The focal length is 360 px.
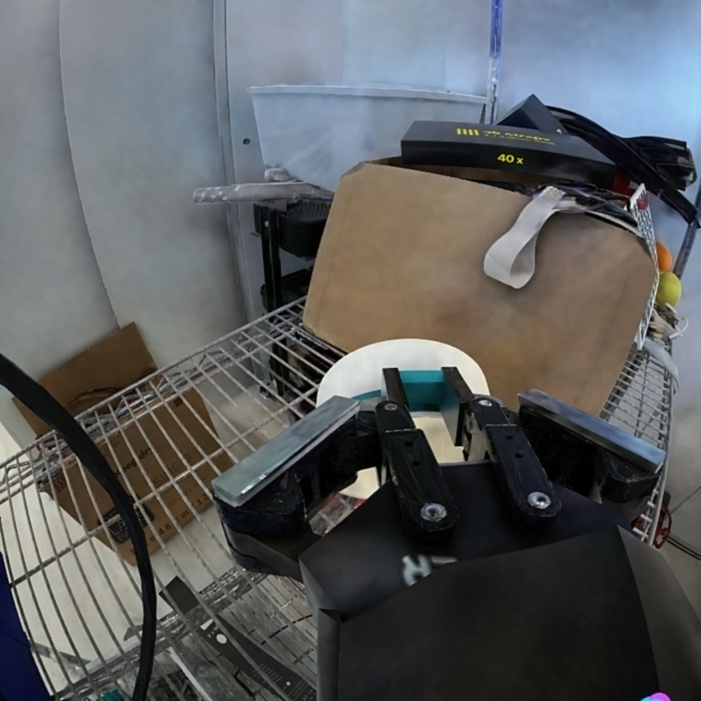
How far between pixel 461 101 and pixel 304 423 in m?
0.84

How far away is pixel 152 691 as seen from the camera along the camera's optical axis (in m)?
0.38

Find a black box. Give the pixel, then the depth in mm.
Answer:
(457, 136), 364 mm

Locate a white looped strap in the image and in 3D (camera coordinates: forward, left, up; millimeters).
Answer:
(518, 268), at (302, -155, 75)

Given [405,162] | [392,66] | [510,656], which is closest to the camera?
[510,656]

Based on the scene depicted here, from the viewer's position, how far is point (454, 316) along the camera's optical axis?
35.1cm

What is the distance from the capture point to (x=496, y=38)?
0.54 m

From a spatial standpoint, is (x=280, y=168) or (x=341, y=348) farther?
(x=280, y=168)

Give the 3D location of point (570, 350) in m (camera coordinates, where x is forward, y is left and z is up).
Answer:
(0.287, -0.200, 0.000)

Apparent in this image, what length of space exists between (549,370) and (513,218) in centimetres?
14.6

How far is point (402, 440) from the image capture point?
0.325 ft

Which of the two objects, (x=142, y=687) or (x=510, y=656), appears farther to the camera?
(x=142, y=687)

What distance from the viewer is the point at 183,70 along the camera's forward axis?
0.68 meters

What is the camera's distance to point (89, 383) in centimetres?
84.0

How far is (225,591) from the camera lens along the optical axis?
0.21 m

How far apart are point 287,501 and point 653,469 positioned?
0.10 meters

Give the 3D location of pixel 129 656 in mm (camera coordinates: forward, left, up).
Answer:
(158, 159, -221)

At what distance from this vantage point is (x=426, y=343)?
0.678 ft

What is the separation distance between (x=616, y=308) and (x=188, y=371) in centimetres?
47.8
